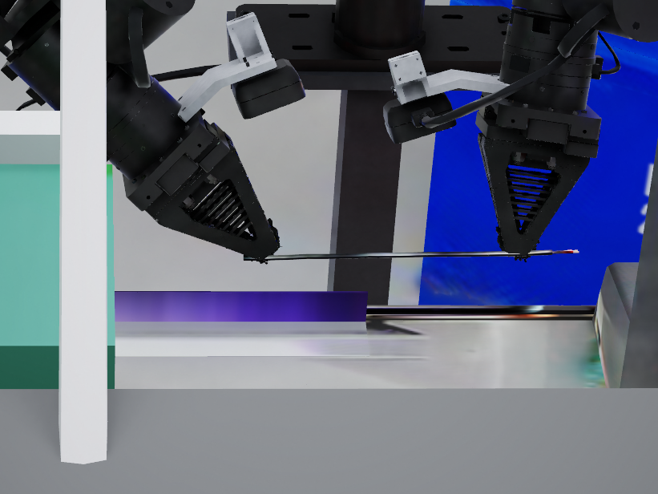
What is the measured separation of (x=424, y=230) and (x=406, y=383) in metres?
1.320

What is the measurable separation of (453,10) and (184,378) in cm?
42.6

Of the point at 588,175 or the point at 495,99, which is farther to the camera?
the point at 588,175

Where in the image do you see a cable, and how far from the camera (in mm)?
(382, 254), 1908 mm

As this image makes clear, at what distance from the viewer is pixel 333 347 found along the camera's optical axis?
1.877 m

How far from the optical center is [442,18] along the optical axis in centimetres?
213.2

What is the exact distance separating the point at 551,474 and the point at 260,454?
9.6 cm

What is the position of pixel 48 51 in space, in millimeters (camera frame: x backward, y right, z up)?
(-1843, -173, 120)

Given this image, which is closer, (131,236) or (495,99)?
(495,99)

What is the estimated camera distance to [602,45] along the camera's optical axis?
281.1 centimetres

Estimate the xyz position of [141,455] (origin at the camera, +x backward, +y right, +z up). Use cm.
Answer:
(-97.4, -6.1, -6.8)

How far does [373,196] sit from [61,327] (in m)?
1.193

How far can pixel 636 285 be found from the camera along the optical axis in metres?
1.504

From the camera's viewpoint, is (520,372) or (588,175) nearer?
(520,372)

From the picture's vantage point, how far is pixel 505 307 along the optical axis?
1.913 m

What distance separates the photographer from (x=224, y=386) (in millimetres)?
1842

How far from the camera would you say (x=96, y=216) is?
1013 millimetres

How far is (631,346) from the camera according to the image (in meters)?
1.517
